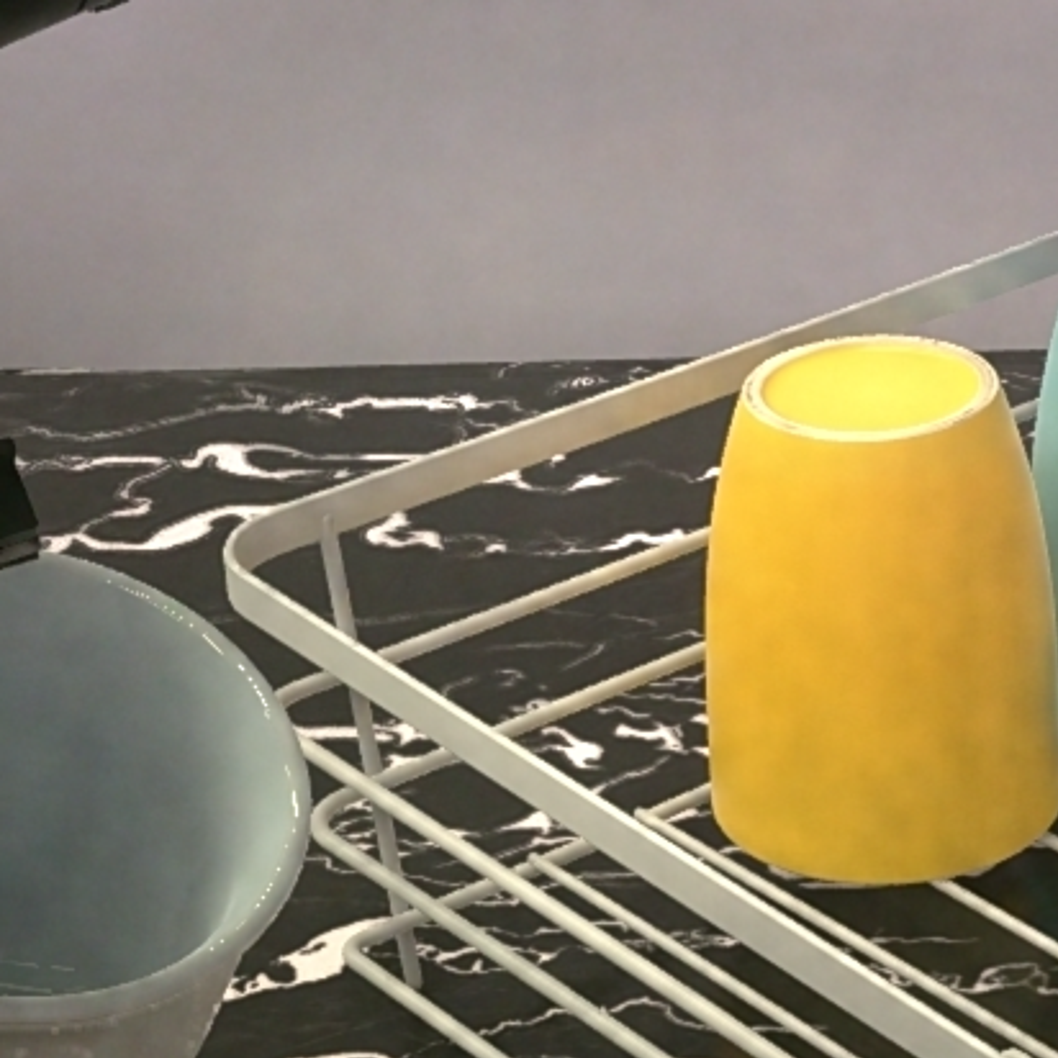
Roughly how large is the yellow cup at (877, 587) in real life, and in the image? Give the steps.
Real span ≈ 12.2 cm
Opposite edges: (865, 336), (892, 883)
Apparent span = √((892 − 865)² + (883 − 336)²) = 548 px
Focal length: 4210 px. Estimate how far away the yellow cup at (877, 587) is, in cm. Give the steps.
Depth = focal length × real span / apparent span = 4210 × 12.2 / 548 = 93.7 cm
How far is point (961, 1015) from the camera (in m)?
0.933
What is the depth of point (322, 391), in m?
1.222
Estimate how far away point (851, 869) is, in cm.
93.2
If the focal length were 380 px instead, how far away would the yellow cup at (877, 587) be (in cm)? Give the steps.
Depth = focal length × real span / apparent span = 380 × 12.2 / 548 = 8.5 cm
